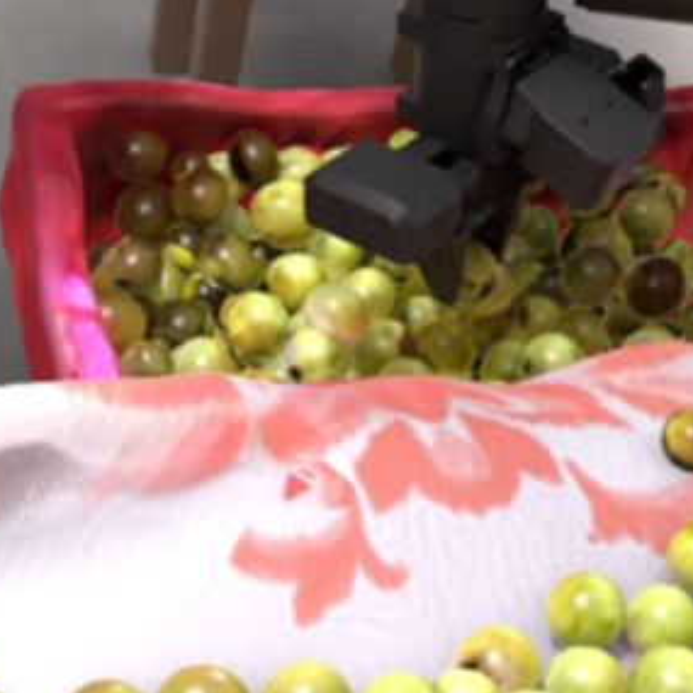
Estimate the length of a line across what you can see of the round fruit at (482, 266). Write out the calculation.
Real span ≈ 2.8 cm
Edges: (475, 303), (486, 246)
Span in the image = sqrt((486 - 475)^2 + (303 - 246)^2) = 58 px
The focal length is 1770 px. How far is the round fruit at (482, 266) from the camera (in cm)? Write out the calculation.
Distance from the camera = focal length * real span / span in the image = 1770 * 2.8 / 58 = 85.4 cm
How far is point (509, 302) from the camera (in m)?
0.93
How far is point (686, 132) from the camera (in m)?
1.02
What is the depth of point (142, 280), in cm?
87.6
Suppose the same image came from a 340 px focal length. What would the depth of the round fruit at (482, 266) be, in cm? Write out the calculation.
Distance from the camera = focal length * real span / span in the image = 340 * 2.8 / 58 = 16.4 cm
